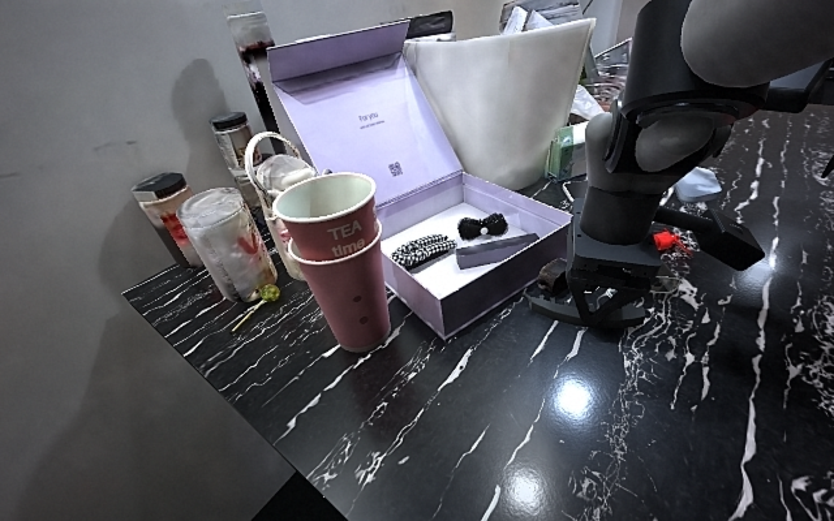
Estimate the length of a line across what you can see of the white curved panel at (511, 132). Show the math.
Physical span ≈ 24.5 cm
Opposite edges: (498, 35), (519, 189)
Span in pixels = √((519 - 498)² + (189 - 35)²) = 155 px
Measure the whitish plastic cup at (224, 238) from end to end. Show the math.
Physical span ≈ 15.4 cm
Opposite edges: (202, 192), (255, 299)
Span in pixels = √((255 - 202)² + (299 - 192)²) = 119 px
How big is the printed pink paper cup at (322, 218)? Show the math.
Physical span ≈ 7.7 cm
Opposite edges: (285, 226), (374, 208)
Span in pixels = √((374 - 285)² + (226 - 208)²) = 91 px
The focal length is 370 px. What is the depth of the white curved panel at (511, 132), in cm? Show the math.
Distance = focal length · physical span / span in pixels = 370 · 24.5 / 155 = 58.5 cm
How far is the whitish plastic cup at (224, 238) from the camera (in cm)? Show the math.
Distance = focal length · physical span / span in pixels = 370 · 15.4 / 119 = 47.9 cm
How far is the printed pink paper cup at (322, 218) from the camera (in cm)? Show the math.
Distance = focal length · physical span / span in pixels = 370 · 7.7 / 91 = 31.3 cm
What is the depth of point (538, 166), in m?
0.653
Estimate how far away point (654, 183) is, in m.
0.278
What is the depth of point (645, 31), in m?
0.192
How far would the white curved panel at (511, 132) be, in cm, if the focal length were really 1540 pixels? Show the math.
Distance = focal length · physical span / span in pixels = 1540 · 24.5 / 155 = 243.4 cm
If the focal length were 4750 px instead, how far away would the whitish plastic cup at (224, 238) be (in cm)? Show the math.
Distance = focal length · physical span / span in pixels = 4750 · 15.4 / 119 = 614.7 cm
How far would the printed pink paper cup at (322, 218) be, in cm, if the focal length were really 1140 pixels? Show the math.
Distance = focal length · physical span / span in pixels = 1140 · 7.7 / 91 = 96.5 cm
